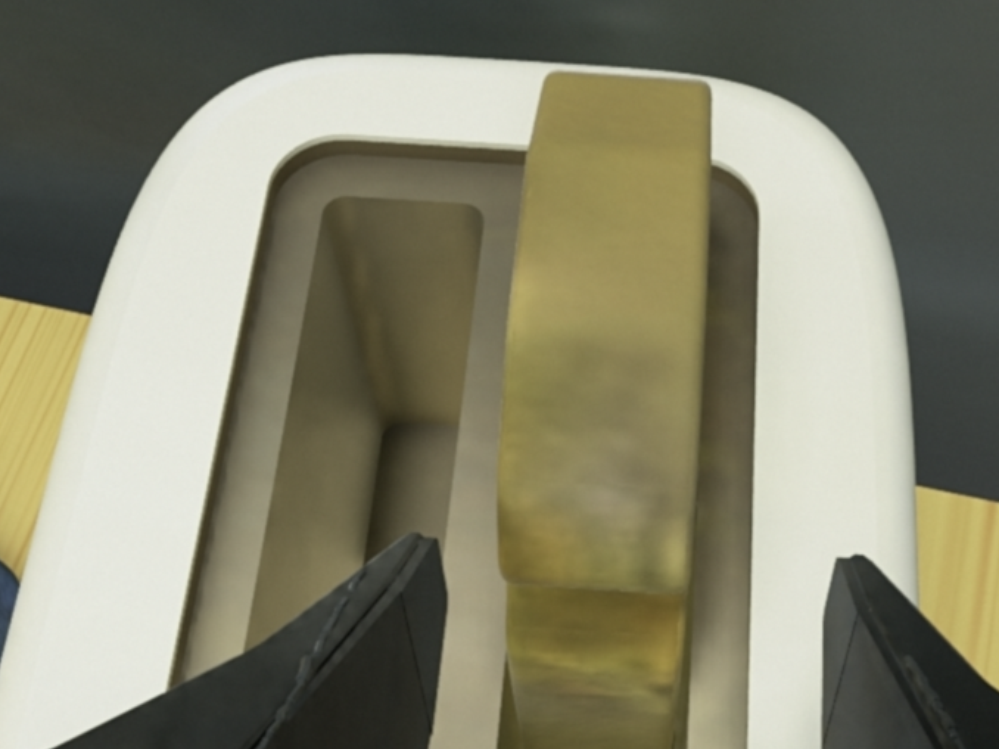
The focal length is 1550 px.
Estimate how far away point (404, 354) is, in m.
0.316
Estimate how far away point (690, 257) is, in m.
0.200
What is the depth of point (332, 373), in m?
0.284
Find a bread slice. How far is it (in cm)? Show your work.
Position in the image: (582, 472)
Endpoints: (498, 439), (699, 451)
Span in the image = sqrt((699 - 498)^2 + (451 - 439)^2) = 201 px
Physical span ≈ 2.5 cm
Depth = focal length * physical span / span in the image = 1550 * 2.5 / 201 = 19.3 cm
